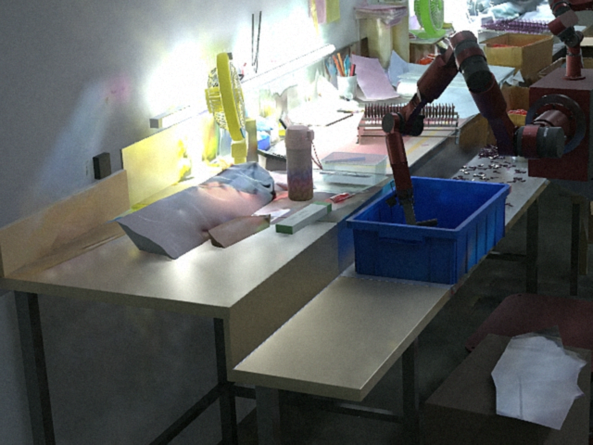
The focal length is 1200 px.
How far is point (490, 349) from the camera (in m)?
3.338
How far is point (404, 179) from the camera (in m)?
3.074
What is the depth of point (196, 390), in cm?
373.2
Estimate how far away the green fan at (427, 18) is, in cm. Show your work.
True size ≈ 10.9 cm
Endpoints: (417, 20), (443, 17)
Size in pixels = √((443 − 417)² + (20 − 17)²) = 26 px
Distance = focal length × true size ÷ size in pixels = 1200 × 10.9 ÷ 26 = 503.1 cm
